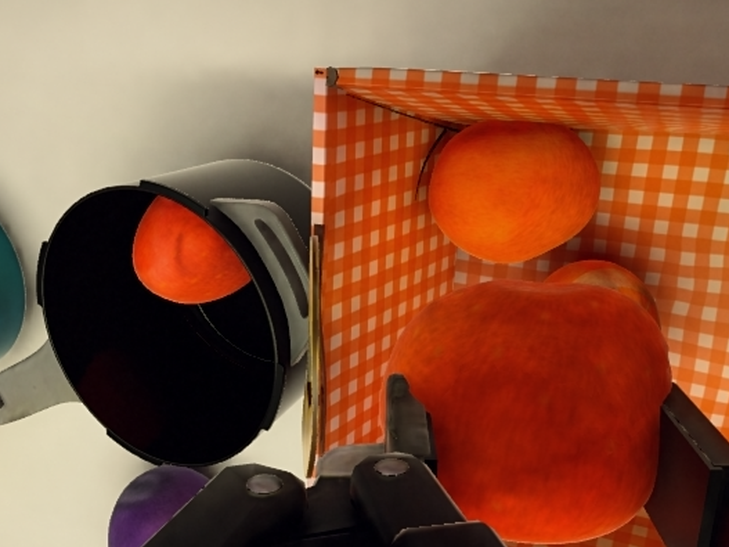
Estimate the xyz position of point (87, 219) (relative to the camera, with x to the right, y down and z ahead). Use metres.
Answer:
(-0.111, -0.022, 0.338)

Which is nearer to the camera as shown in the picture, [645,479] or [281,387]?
[645,479]

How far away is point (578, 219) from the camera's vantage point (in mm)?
299

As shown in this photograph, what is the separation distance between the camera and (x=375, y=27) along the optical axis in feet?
1.14

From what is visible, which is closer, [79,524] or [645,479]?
[645,479]

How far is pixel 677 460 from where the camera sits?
144 millimetres

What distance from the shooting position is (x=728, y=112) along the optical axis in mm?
227

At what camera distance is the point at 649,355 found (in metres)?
0.15

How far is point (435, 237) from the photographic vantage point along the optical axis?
0.33m

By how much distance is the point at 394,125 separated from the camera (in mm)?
294

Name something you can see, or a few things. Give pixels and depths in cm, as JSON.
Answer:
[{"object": "orange fruit", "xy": [512, 189], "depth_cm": 28.8}, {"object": "reddish-orange fruit", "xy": [587, 364], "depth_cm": 14.5}, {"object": "teal pan", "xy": [10, 316], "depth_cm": 43.7}]

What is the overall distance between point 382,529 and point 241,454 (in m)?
0.34

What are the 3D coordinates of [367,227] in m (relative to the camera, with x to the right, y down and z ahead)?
(0.001, -0.015, 0.293)

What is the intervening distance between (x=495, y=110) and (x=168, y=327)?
0.656 ft

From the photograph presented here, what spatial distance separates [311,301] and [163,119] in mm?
186

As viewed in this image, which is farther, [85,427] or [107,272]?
[85,427]

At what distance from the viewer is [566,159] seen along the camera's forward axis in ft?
0.96

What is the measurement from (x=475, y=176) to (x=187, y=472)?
0.23 m
